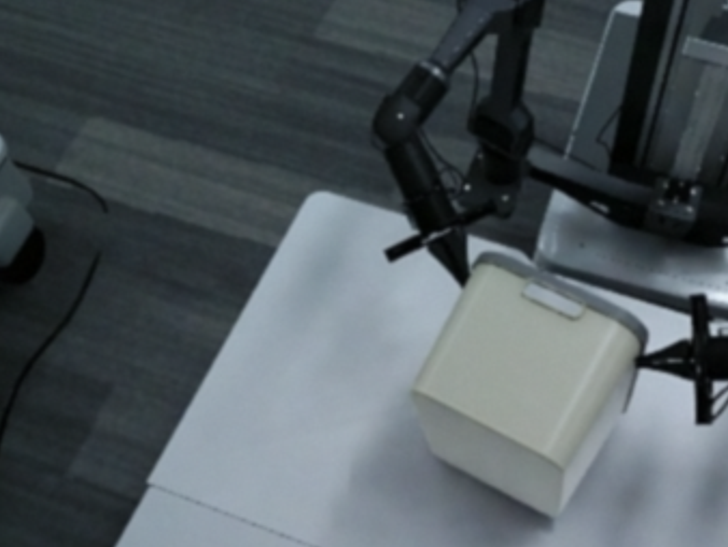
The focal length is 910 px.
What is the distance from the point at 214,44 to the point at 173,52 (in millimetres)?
126

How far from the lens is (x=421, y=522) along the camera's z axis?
1.348 meters

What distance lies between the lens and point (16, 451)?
7.621 feet

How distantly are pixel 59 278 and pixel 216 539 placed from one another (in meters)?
1.382

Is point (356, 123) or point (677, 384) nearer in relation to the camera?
point (677, 384)

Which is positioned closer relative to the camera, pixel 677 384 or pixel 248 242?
pixel 677 384

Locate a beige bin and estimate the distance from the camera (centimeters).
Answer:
(492, 362), 110.8 centimeters

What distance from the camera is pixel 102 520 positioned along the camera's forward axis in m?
2.202

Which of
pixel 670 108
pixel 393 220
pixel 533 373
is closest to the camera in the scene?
pixel 533 373

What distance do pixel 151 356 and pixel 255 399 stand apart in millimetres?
993

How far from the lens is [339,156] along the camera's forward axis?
2.678 meters

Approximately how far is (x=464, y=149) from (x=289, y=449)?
1417 mm

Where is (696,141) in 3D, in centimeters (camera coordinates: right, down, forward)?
(51.9, -20.9, 138.6)

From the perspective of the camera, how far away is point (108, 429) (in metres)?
2.321

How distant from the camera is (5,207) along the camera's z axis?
2371 mm

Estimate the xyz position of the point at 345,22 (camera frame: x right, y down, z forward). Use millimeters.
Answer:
(-50, -782, 2948)

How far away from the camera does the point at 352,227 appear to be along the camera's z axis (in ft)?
5.378

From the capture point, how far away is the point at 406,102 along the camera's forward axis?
120.3cm
